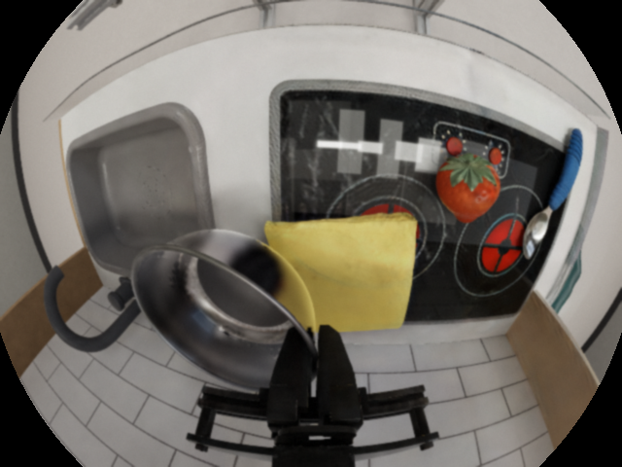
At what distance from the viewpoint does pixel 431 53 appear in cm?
9.6

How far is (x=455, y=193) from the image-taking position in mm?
102

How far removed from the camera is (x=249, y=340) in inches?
6.26

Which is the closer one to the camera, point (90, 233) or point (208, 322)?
point (208, 322)

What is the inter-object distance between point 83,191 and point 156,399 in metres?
0.272

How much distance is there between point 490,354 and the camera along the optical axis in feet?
0.565

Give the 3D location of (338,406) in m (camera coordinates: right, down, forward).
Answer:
(0.010, 0.063, 0.064)

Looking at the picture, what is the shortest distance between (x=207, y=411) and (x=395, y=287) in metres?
0.149

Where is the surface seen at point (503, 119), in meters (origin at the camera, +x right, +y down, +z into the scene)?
(0.134, -0.079, 0.101)

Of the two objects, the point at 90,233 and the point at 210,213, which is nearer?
the point at 210,213

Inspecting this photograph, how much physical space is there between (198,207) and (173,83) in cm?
10.2

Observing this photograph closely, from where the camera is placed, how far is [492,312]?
172 millimetres

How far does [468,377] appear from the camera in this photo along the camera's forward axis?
15.4cm

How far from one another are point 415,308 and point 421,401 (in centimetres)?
11.8

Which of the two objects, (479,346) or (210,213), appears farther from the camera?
(479,346)

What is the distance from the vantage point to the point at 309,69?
113 millimetres

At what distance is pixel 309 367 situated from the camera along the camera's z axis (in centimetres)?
8.0
